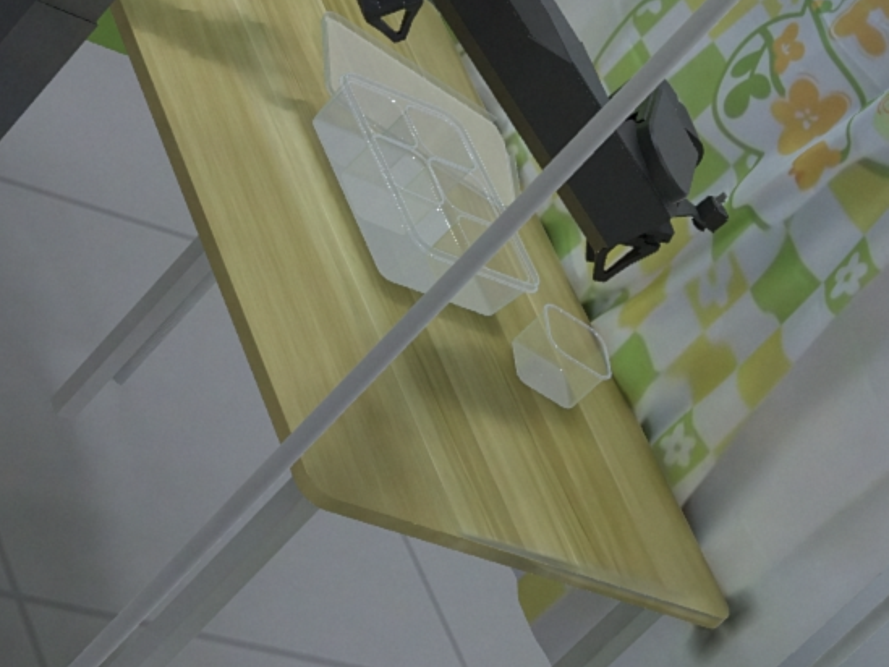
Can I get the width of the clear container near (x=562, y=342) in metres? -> ~0.10 m
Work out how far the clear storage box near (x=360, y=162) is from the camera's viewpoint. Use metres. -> ~3.66 m
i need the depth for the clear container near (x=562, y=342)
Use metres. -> ~3.69 m
